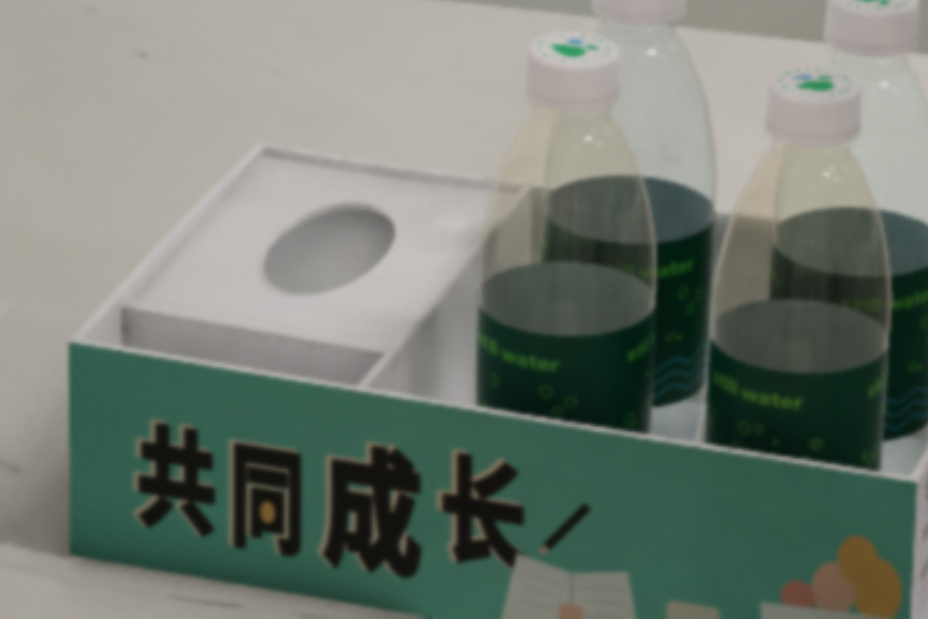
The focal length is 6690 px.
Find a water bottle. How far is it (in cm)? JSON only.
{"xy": [586, 186], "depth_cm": 224.3}
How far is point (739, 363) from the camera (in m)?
2.245
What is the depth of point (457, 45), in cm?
275.7
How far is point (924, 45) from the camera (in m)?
3.197
